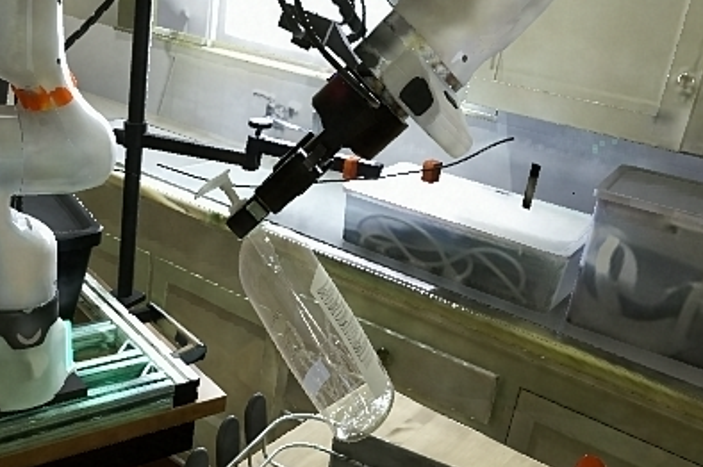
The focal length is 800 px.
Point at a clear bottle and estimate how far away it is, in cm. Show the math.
Location: (354, 396)
Edge pixels: (253, 228), (375, 431)
Size in pixels = sqrt((375 - 253)^2 + (431 - 228)^2) = 237 px
True size: about 20.9 cm
Distance from the camera = focal length * true size / size in pixels = 800 * 20.9 / 237 = 70.5 cm
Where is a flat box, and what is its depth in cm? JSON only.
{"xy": [379, 227], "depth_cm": 166.9}
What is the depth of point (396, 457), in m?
0.826
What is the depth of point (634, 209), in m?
1.354
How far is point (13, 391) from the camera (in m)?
1.039
